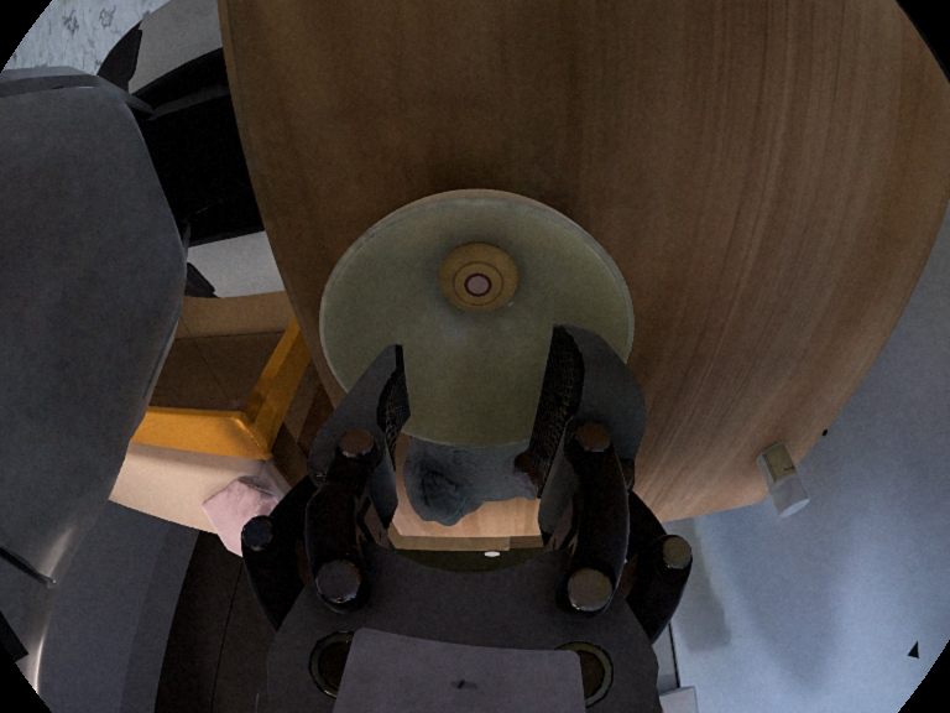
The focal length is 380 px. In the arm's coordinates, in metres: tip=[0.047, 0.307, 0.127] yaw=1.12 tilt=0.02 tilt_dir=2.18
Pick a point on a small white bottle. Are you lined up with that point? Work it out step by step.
Small white bottle: pixel (774, 477)
Going straight down, the gripper lands at: (476, 276)
Gap right in the picture ≈ 0.296 m
Gap up in the picture ≈ -0.182 m
Picture right, in the arm's axes = (cos(yaw), sin(yaw)) = (cos(1.12), sin(1.12)) = (0.436, 0.900)
Picture up, in the arm's axes = (-sin(yaw), cos(yaw)) = (-0.900, 0.436)
Move = gap right × picture right + gap up × picture up = 0.296 × (0.436, 0.900) + (-0.182) × (-0.900, 0.436) = (0.293, 0.187) m
Goal = tip + move = (0.047, 0.307) + (0.293, 0.187) = (0.340, 0.494) m
Distance to move = √(0.293² + 0.187²) = 0.348 m
Lined up (within 0.02 m)? 0.348 ≥ 0.02, so no
